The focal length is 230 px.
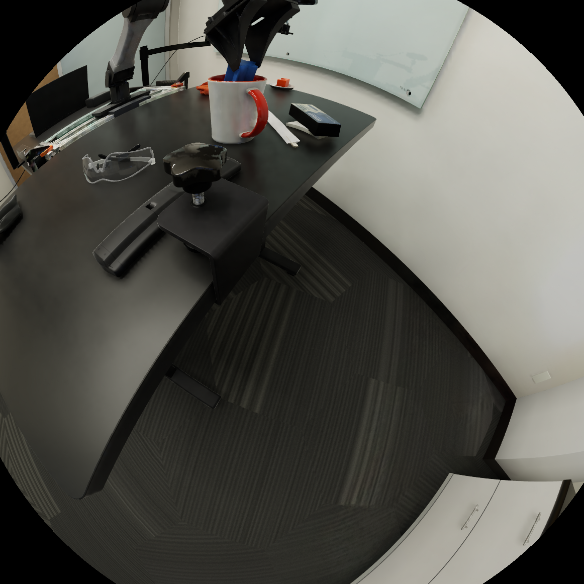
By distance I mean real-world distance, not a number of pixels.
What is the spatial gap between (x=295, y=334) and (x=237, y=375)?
0.326 metres

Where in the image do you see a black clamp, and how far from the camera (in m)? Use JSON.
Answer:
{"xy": [207, 208], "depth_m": 0.172}

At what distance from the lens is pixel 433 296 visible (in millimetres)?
1209

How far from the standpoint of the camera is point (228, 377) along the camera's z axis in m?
0.926

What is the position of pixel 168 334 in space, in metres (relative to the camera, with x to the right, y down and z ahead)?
(-0.097, 0.033, 0.163)

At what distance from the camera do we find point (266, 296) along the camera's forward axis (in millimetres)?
1144

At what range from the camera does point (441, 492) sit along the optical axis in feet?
2.276

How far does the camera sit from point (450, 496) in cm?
62.6

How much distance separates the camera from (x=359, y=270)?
1.319 meters

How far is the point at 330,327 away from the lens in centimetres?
111.4

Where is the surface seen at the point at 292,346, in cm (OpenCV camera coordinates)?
(0.1, 24.5, 104.0)

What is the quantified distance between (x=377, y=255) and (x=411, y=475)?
1.290 m

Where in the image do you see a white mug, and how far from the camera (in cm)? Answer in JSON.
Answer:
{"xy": [238, 119], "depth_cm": 27.6}

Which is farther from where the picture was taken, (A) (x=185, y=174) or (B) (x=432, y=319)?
(B) (x=432, y=319)

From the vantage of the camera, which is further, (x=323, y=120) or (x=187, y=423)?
(x=187, y=423)

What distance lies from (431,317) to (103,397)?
59.18 inches

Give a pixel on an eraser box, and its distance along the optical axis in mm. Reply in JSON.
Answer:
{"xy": [319, 124], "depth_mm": 336}

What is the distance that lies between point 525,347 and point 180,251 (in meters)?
1.547

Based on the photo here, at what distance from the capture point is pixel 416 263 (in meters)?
1.199

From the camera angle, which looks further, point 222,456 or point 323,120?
point 222,456

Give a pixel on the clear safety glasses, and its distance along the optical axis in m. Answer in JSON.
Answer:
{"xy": [127, 161], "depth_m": 0.227}
